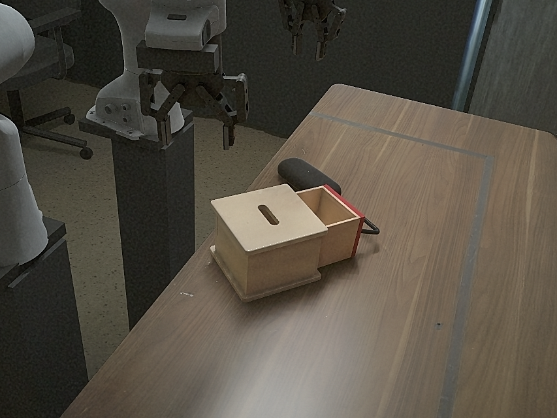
Distance from the spot at pixel 262,270 to the light wooden box at 291,255?
Around 0.05 meters
Tell me how far into the scene the light wooden box at 291,255 sits, measured from the camera.
Around 1.04 meters
Checking: how far is the spot at pixel 449,161 from my camera right now?
Around 1.47 meters
How far does the spot at pixel 84,261 lie from the point of view of this shot?
Around 2.40 meters
